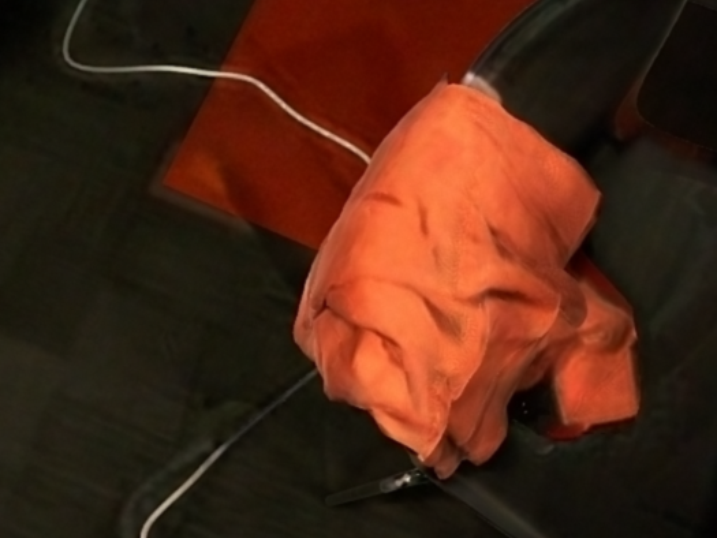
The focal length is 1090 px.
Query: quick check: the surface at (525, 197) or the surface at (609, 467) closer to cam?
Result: the surface at (525, 197)
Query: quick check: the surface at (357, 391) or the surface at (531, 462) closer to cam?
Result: the surface at (357, 391)
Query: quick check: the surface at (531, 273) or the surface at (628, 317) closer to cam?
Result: the surface at (531, 273)
